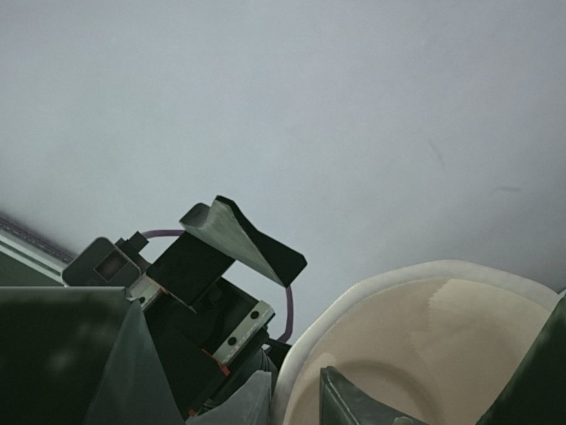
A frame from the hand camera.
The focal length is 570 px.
Prompt: Taking depth into account, what's the distance between the spot at pixel (x=159, y=74) and the spot at pixel (x=63, y=122) (inches)? Just the number.
Response: 6.0

Prompt: Taking depth into account, what's the distance between the spot at pixel (x=110, y=148) and the spot at pixel (x=349, y=308) (inches)? Just the number.
Response: 26.4

Prompt: Taking depth into account, what's the distance between the spot at pixel (x=181, y=409) and the spot at pixel (x=426, y=315) (inches)? Just the number.
Response: 7.3

